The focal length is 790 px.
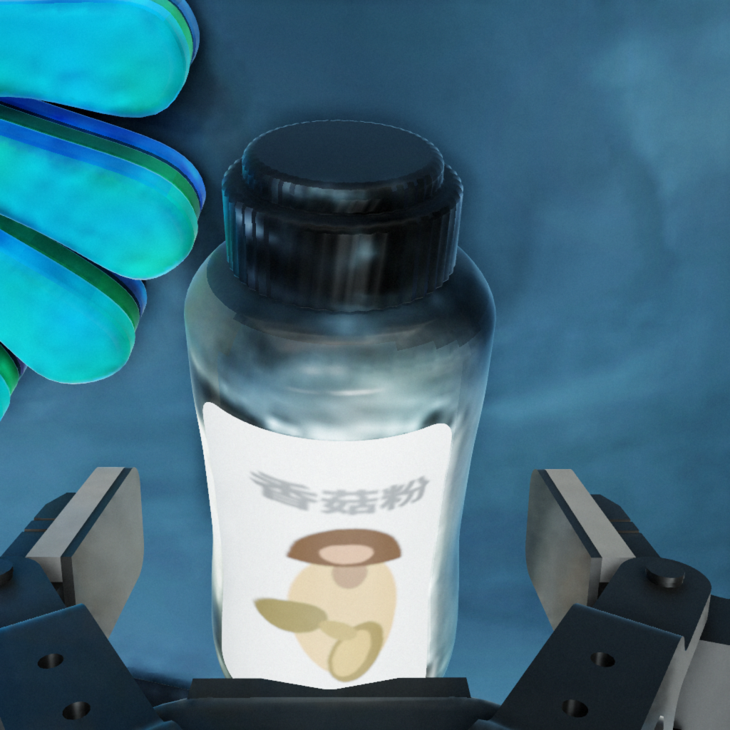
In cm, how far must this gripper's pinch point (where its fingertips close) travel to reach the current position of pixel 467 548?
9.2

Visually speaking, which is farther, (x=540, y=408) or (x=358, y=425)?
(x=540, y=408)

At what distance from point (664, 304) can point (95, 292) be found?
12.9cm

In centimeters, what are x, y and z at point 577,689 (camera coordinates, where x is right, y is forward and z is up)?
(2.1, 7.8, -3.2)

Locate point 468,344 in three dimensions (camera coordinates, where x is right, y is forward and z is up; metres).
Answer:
(0.018, 0.135, 0.003)

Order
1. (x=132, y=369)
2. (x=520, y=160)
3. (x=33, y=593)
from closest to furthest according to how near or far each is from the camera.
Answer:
(x=33, y=593) < (x=520, y=160) < (x=132, y=369)

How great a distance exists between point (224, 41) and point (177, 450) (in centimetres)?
10.6

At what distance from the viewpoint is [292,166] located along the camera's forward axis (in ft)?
0.414

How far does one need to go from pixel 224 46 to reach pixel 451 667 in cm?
20.9

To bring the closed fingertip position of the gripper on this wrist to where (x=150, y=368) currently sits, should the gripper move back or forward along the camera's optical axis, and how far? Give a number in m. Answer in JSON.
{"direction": "forward", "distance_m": 0.041}

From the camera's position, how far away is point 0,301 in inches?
6.09

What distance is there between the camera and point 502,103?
0.160 meters

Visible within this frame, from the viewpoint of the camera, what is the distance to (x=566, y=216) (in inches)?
6.88

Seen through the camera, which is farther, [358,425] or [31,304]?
[31,304]

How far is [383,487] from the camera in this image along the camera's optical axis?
0.140 meters

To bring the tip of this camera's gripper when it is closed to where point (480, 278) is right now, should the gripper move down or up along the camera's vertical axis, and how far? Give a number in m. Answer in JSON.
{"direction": "up", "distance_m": 0.044}

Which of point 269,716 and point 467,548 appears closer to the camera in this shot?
point 269,716

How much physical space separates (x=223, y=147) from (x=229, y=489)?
7.0 cm

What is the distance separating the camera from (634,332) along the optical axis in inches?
7.58

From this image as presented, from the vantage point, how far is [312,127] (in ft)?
0.466

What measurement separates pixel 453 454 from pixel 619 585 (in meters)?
0.046

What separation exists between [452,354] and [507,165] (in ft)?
0.184

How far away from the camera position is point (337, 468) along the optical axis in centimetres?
13.5

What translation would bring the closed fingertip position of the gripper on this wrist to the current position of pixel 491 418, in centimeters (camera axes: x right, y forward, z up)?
(3.9, 5.2, 1.4)

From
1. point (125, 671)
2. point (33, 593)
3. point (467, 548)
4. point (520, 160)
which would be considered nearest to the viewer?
point (125, 671)

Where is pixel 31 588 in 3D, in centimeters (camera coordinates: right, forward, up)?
(-4.4, 10.3, -2.9)

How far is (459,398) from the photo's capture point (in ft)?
0.454
